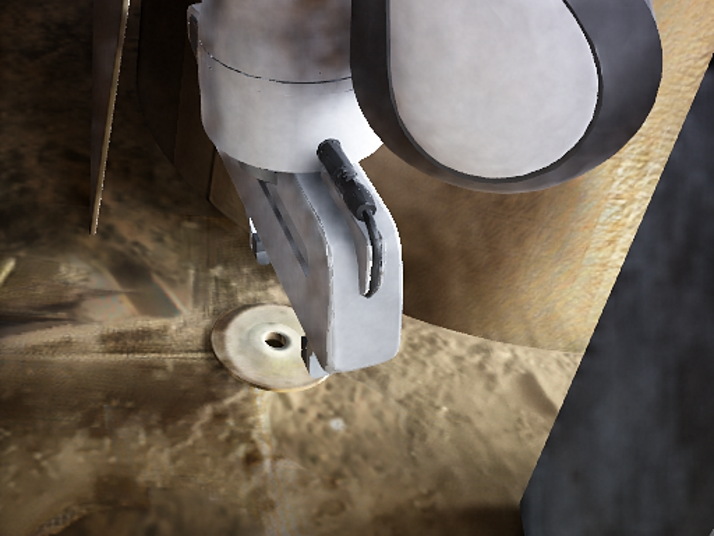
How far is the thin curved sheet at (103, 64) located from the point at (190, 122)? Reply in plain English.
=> Measured in 3D, the distance from the thin curved sheet at (103, 64) to the point at (190, 122) is 0.065 meters.
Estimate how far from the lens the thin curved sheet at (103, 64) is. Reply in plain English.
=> Relative to the camera, the thin curved sheet at (103, 64) sits at a depth of 0.653 meters.
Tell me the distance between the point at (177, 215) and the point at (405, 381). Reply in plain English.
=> In the real scene, the point at (177, 215) and the point at (405, 381) are separated by 0.187 meters, point to point.
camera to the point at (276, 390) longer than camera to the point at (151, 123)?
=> nope
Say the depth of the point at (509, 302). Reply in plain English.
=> In camera coordinates, the point at (509, 302) has a depth of 0.624 meters.
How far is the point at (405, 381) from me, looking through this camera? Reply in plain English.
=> By my estimate, the point at (405, 381) is 0.594 meters from the camera.
